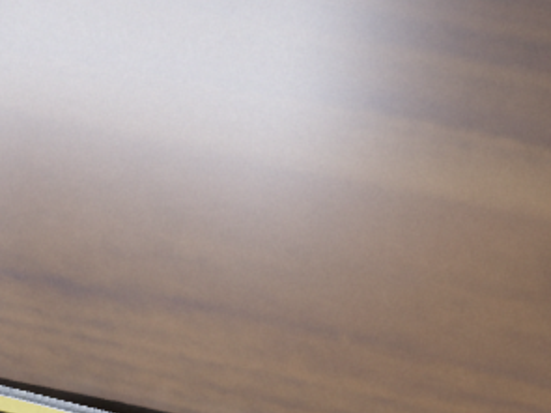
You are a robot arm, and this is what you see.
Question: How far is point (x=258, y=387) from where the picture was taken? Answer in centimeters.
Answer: 17.4

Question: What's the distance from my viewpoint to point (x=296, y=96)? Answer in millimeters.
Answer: 145

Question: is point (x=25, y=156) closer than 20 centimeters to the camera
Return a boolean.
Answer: true

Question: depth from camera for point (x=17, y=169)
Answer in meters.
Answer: 0.165

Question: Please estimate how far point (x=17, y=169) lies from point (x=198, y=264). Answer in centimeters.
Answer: 4.1

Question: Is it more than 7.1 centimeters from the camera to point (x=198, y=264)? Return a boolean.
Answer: true

